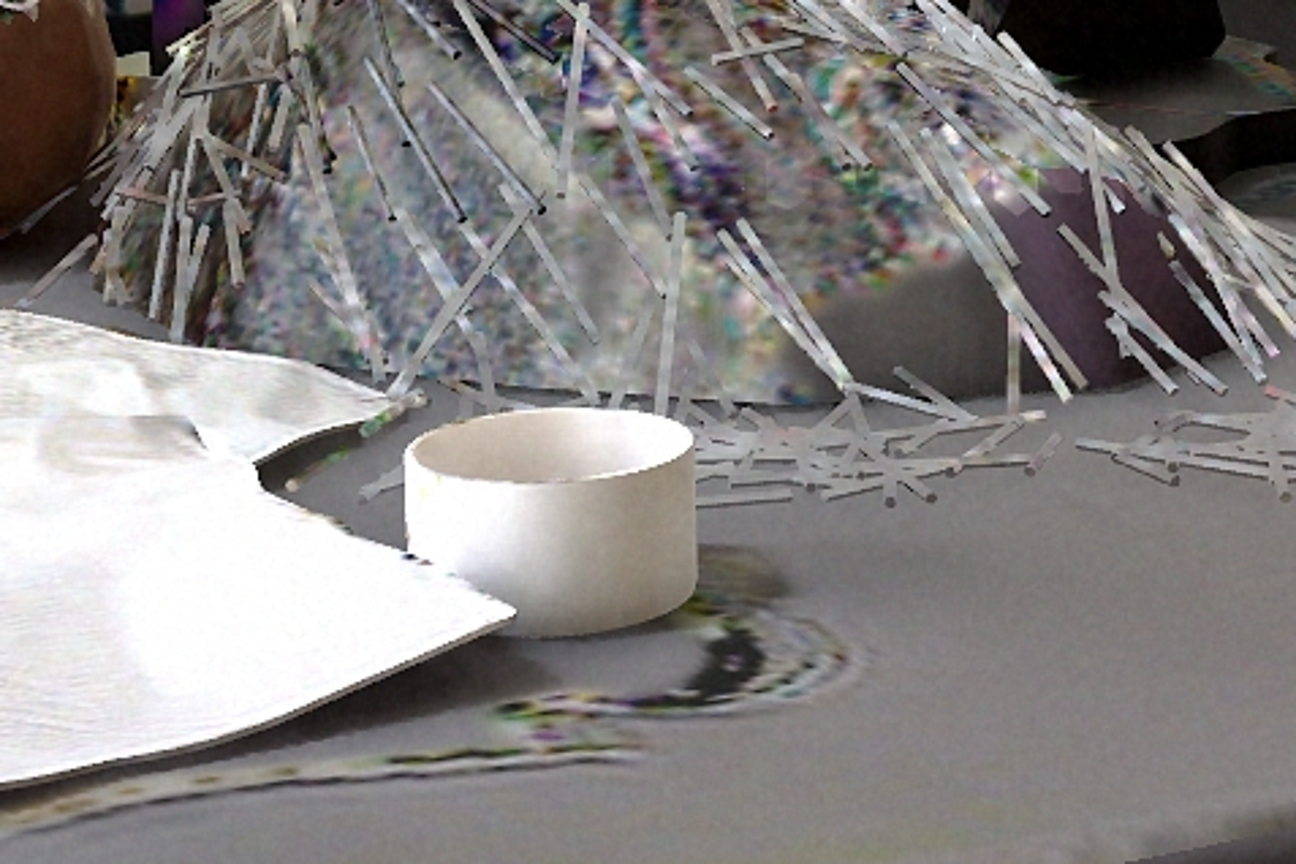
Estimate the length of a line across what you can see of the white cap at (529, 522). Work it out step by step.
True span ~ 3.7 cm
Endpoints: (407, 525), (695, 519)
Apparent span = sqrt((695 - 407)**2 + (525 - 519)**2) = 288 px
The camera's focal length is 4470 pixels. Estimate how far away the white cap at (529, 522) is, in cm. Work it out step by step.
Distance = focal length * true span / apparent span = 4470 * 3.7 / 288 = 57.4 cm
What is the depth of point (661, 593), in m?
0.580
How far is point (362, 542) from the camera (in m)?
0.594
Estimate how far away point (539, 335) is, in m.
0.690
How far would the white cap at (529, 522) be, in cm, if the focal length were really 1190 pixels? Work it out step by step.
Distance = focal length * true span / apparent span = 1190 * 3.7 / 288 = 15.3 cm
